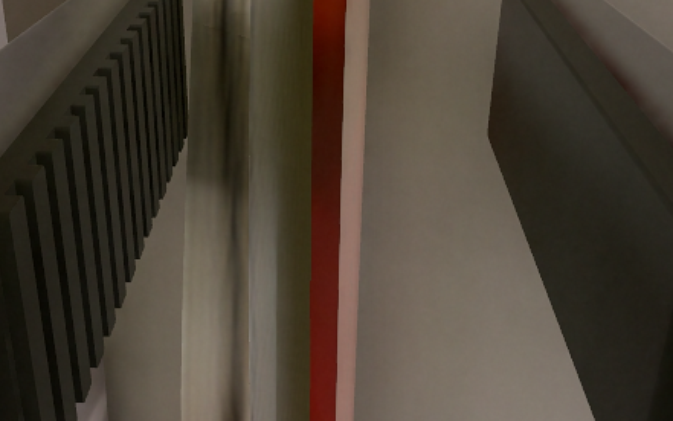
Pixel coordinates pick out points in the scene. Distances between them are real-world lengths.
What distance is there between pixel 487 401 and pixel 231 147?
9.0 cm

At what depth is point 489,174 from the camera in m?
0.15

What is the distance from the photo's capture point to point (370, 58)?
148 millimetres

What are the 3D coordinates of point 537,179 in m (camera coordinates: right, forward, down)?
(0.019, 0.086, -0.003)

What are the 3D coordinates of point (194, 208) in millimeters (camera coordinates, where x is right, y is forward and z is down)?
(-17, 110, 0)

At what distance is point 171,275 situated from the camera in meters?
0.17

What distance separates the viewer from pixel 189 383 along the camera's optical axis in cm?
12.2

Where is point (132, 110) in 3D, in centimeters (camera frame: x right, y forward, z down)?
(-1.8, 8.0, -0.9)

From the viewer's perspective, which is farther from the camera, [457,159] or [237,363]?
[457,159]

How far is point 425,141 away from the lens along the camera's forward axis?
0.15 metres

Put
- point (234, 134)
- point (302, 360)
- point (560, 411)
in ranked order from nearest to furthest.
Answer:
point (234, 134) < point (302, 360) < point (560, 411)

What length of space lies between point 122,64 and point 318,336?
5.5 centimetres

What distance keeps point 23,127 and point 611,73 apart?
4.6 centimetres

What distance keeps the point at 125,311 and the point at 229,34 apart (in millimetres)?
88

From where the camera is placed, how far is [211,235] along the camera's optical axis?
0.365 ft

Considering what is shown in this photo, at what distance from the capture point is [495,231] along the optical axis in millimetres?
157

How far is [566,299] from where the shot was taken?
75 mm

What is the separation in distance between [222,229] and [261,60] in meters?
0.02

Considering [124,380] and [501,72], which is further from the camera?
[124,380]

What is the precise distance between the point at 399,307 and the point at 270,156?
0.06 meters

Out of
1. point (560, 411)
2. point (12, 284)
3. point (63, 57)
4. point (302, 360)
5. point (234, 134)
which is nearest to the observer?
point (12, 284)

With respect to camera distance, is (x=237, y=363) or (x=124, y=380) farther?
(x=124, y=380)

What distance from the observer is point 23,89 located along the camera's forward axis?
0.07 metres
